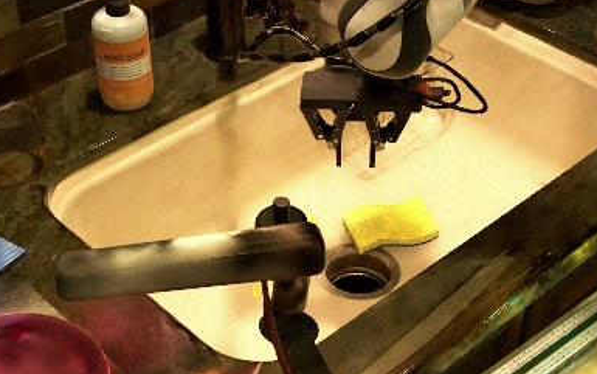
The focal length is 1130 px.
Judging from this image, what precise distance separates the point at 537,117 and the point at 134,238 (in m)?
0.606

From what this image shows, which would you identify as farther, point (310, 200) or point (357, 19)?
point (310, 200)

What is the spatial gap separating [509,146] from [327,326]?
43.5 cm

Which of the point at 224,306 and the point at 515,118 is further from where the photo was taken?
the point at 515,118

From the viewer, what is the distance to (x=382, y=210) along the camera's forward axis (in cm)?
157.3

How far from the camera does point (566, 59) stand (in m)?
1.556

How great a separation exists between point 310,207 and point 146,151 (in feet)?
0.973

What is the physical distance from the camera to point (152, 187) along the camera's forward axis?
143.1 centimetres

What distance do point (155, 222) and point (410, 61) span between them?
477mm

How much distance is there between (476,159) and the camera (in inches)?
66.25

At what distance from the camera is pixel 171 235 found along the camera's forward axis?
4.889 feet

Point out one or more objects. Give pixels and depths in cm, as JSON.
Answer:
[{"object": "yellow sponge", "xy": [393, 219], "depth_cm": 155.9}]

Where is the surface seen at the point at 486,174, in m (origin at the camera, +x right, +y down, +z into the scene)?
(0.275, -0.018, 1.657)

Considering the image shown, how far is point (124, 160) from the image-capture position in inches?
54.79

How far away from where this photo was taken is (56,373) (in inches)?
41.93

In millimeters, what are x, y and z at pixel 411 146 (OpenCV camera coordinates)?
(171, -61, 1708)

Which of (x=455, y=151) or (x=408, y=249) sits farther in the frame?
(x=455, y=151)

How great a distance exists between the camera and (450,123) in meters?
1.732
